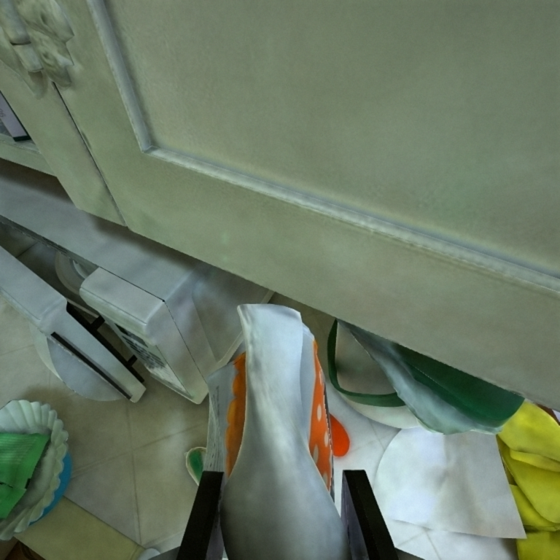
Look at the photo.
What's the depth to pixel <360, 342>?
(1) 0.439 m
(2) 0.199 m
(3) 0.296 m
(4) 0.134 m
(3) 0.296 m
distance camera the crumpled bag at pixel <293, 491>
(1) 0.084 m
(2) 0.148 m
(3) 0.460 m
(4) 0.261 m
(1) 0.084 m
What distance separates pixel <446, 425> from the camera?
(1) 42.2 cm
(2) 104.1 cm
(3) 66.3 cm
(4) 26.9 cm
(4) 26.9 cm
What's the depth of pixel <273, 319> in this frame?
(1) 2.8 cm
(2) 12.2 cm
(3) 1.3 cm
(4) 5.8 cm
(2) 12.2 cm
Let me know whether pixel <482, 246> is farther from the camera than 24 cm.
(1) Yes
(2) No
(2) No
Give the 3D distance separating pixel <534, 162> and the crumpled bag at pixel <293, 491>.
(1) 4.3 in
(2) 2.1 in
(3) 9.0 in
(1) 4.3 in
